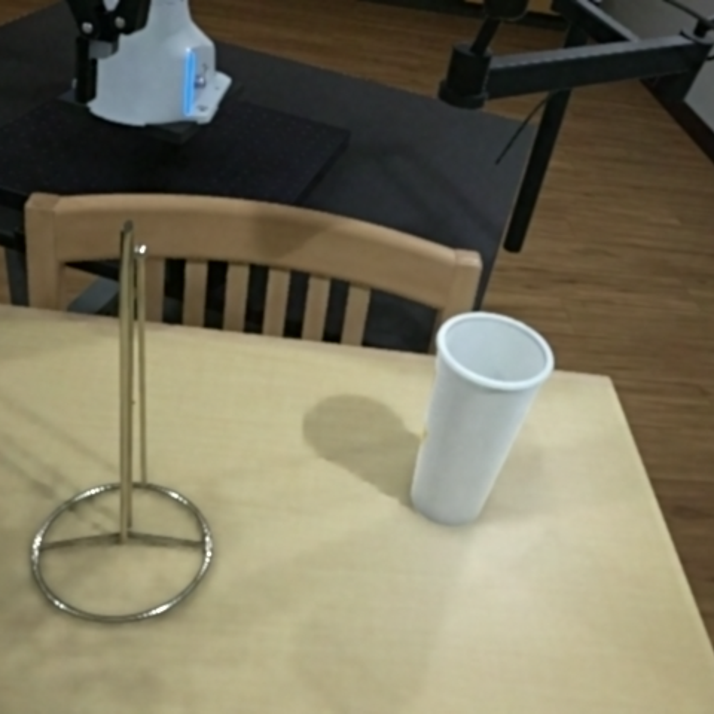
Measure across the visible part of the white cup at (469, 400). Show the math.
True size ≈ 18.4 cm
Opposite edges: (415, 507), (511, 319)
Size in pixels = sqrt((511 - 415)^2 + (507 - 319)^2) = 211 px
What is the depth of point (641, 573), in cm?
71.3
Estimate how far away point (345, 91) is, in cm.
154.9
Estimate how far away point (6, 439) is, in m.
0.712
